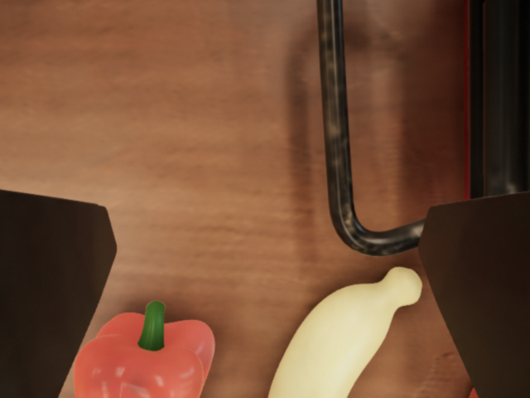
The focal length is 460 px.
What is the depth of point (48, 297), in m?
0.07
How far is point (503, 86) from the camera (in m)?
0.14
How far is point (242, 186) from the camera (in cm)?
18.6
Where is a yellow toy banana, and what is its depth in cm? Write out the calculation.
Pixel: (357, 311)
Endpoints: (310, 311), (372, 357)
Span in pixels = sqrt((372 - 310)**2 + (357 - 311)**2) = 77 px
True span ~ 2.8 cm
Distance = focal length * true span / span in pixels = 460 * 2.8 / 77 = 16.7 cm
